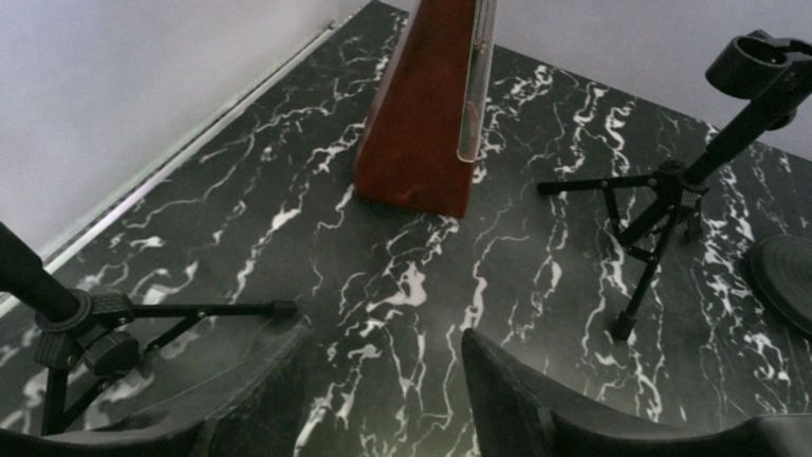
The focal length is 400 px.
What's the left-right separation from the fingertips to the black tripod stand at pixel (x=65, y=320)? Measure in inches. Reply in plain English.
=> The side offset from the fingertips to the black tripod stand at pixel (x=65, y=320) works out to 5.9 inches left.
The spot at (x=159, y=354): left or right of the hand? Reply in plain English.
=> To grasp the spot at (x=159, y=354), the jaws have to slide left.
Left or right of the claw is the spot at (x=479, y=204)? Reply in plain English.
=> The spot at (x=479, y=204) is positioned to the gripper's right.
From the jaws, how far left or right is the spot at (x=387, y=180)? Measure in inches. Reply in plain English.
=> Taken left-right from the claw, the spot at (x=387, y=180) is located 0.2 inches left.
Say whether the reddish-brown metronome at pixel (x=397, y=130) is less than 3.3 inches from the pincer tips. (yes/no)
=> no
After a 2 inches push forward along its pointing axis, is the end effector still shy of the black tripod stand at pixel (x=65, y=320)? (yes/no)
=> no
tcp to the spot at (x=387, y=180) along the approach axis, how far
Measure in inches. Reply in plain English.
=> Along the gripper's pointing direction, the spot at (x=387, y=180) lies ahead of the fingertips by 8.0 inches.
